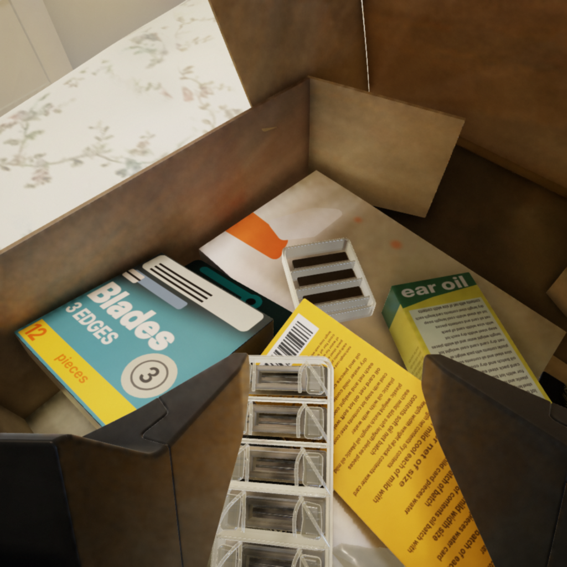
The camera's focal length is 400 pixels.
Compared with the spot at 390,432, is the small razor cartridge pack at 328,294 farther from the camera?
yes

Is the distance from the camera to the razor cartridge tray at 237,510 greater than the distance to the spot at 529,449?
yes

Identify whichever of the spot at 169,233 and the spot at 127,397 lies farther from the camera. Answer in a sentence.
Out of the spot at 169,233 and the spot at 127,397, the one further from the camera is the spot at 169,233.

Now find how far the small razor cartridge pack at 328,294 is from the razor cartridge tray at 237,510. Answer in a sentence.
The Euclidean distance from the razor cartridge tray at 237,510 to the small razor cartridge pack at 328,294 measures 12.1 cm.

